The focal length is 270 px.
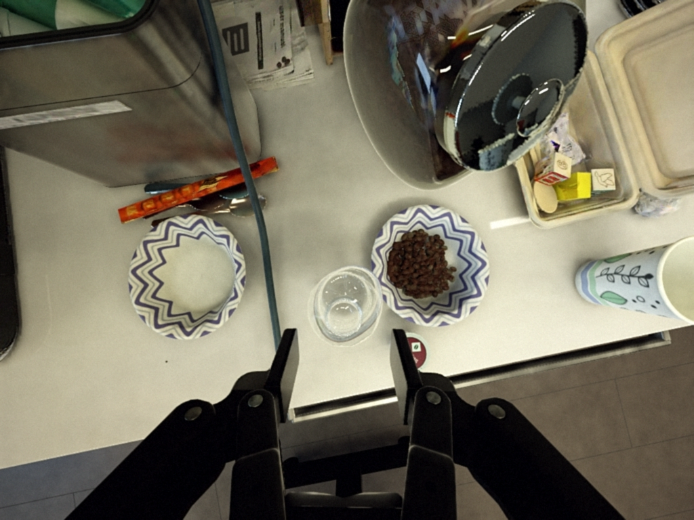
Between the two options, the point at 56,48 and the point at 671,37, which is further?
the point at 671,37

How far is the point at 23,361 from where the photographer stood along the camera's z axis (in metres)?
0.362

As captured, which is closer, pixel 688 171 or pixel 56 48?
pixel 56 48

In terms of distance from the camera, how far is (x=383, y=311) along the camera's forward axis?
0.367m

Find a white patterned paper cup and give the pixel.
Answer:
(644,280)

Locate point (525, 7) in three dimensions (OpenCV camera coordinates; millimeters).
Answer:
(121, -172, 181)

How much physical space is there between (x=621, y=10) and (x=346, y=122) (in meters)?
0.439

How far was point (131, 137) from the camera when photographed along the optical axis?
268mm

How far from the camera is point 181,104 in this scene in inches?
9.13

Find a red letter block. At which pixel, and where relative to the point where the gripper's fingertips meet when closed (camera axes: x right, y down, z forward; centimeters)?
(556, 164), offset (26.2, -16.3, 19.3)

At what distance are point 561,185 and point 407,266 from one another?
0.751 ft

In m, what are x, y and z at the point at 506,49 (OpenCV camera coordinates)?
(0.111, -0.147, 0.186)

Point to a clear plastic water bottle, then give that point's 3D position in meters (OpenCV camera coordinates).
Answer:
(332, 304), at (-0.010, 0.030, 0.180)

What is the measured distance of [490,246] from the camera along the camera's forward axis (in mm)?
373

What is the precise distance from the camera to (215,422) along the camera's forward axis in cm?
8.8

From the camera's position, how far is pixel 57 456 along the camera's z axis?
1.165 ft

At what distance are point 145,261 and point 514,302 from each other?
490 millimetres

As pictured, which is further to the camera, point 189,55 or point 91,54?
point 189,55

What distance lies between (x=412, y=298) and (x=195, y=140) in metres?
0.320

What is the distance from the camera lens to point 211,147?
1.006 feet
